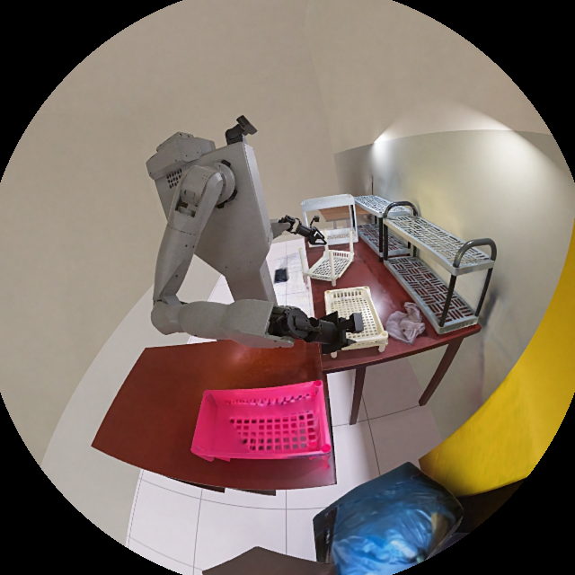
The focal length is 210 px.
The blue plastic bag at (398, 494) is how far from the camera?
1: 8.6 centimetres 2: 14.8 centimetres 3: 43.5 centimetres 4: 25.4 centimetres
3
Is the grey shoe rack at (447, 265) less than 29 centimetres out from the lens?
1: Yes 2: No
2
depth from camera for the white basket at (351, 258)
1: 194.7 centimetres 2: 39.5 centimetres 3: 114.4 centimetres 4: 67.2 centimetres
3
The grey shoe rack at (447, 265) is how far from the cream basket at (367, 296)?
1: 36.5 centimetres 2: 62.0 centimetres
1
Which is more close to camera, the cream basket at (367, 296) or the mauve cloth at (411, 322)?
1: the cream basket 2: the mauve cloth
2
hey which is further back, the surface at (181, 306) or the surface at (253, 215)
1: the surface at (253, 215) 2: the surface at (181, 306)
1
depth of the surface at (332, 202)
1: 44.5 centimetres 2: 75.9 centimetres 3: 129.5 centimetres 4: 26.1 centimetres
3
I'm checking: the surface at (196, 321) further than 97 centimetres from the camera?
1: No 2: Yes
1
